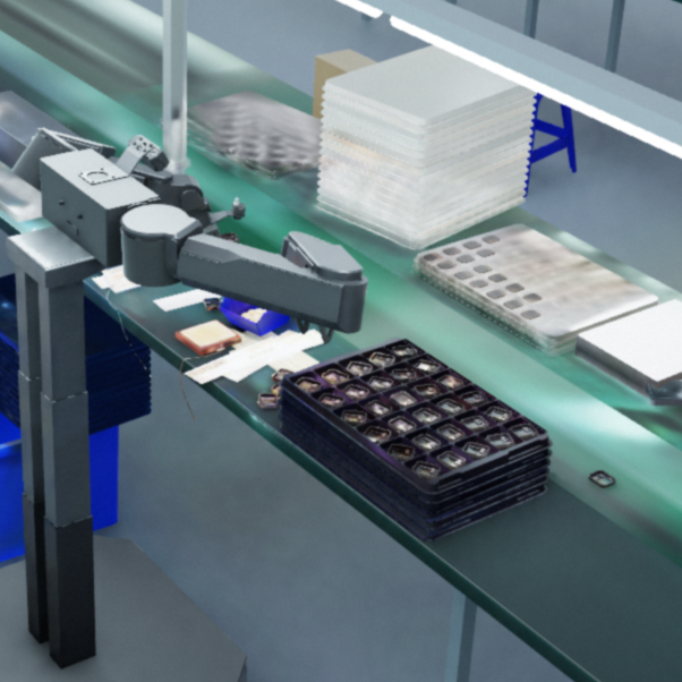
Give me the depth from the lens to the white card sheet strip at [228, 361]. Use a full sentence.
As far as I can tell, the white card sheet strip at [228, 361] is 3.48 m from the camera.
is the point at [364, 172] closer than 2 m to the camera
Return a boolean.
false
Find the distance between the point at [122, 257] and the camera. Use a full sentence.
Relative to the camera, the point at [122, 257] sits at a depth of 2.95 m.
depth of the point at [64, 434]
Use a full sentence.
Measured from the camera, the point at [64, 434] is 3.18 m away.
